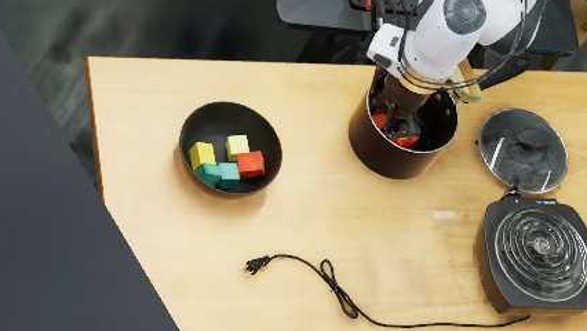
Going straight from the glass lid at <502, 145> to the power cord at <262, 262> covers 0.52 meters.
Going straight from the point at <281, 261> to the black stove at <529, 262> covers 0.40 meters.
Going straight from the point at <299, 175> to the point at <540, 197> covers 0.41 meters.
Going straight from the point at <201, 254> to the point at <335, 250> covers 0.23 meters.
